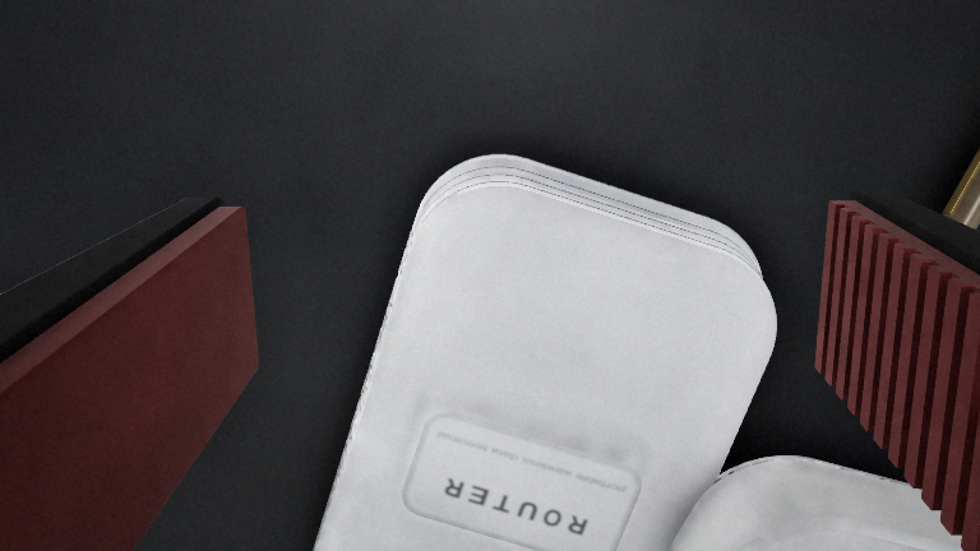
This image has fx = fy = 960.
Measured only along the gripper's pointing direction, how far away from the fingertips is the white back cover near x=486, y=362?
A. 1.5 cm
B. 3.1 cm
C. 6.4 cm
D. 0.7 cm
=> B
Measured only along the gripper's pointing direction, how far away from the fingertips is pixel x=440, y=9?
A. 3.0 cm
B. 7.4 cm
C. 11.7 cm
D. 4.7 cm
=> D
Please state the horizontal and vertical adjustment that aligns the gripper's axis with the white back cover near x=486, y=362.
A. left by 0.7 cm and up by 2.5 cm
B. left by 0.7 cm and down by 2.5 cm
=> B
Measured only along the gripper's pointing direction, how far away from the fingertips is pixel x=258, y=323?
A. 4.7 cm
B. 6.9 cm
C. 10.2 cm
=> A
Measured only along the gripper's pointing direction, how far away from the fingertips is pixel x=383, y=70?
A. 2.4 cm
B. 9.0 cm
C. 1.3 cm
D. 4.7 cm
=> D
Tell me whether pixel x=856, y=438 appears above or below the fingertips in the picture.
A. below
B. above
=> A
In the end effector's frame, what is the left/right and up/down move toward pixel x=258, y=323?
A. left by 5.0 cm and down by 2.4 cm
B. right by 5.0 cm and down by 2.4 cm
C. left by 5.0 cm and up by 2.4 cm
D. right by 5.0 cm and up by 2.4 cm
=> A
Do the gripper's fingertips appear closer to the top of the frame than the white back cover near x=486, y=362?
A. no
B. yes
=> B
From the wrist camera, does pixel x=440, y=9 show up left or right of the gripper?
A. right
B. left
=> B
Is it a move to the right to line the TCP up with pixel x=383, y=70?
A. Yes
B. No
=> B
